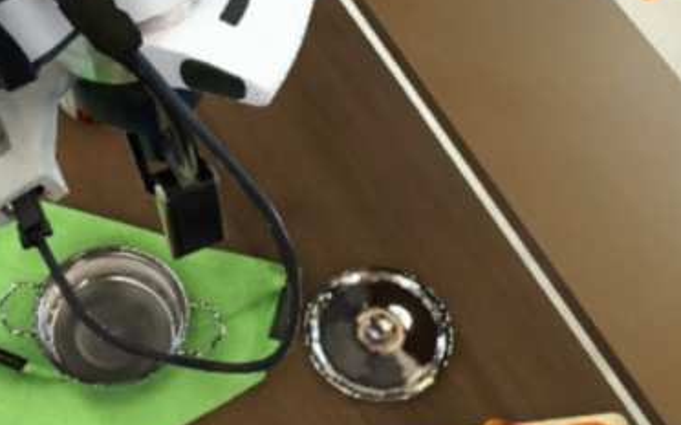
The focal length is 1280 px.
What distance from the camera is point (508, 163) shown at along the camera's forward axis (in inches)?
30.59

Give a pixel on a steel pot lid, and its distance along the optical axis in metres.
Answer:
(356, 314), 0.855 metres

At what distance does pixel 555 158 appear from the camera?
2.568ft

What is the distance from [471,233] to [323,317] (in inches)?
4.92

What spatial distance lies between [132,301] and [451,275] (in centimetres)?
21.7

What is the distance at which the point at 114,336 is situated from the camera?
577mm

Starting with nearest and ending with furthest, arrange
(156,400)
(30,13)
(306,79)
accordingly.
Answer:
(30,13) < (156,400) < (306,79)

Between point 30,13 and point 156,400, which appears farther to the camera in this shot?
point 156,400

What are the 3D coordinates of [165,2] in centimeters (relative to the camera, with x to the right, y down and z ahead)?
(-7.7, -9.2, 55.8)

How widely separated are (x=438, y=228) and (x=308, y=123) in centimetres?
12.3

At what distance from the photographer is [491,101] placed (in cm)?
79.9

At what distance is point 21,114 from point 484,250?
402mm

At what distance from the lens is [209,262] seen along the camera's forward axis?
850 millimetres

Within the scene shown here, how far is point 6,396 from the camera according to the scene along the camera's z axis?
2.628 feet

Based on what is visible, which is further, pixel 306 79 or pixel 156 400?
pixel 306 79

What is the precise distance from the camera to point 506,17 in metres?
0.834

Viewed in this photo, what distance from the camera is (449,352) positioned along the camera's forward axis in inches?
33.38

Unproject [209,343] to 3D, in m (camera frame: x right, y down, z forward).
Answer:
(-0.086, 0.086, 0.836)
